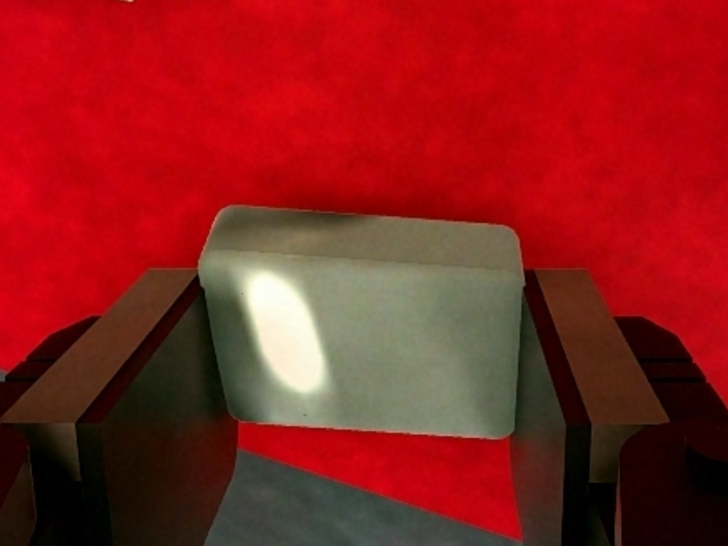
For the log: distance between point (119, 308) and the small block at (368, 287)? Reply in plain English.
I'd say 0.021 m.

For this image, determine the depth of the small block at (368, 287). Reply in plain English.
That's 0.088 m.

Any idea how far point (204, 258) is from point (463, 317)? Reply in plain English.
Roughly 0.024 m in a straight line.

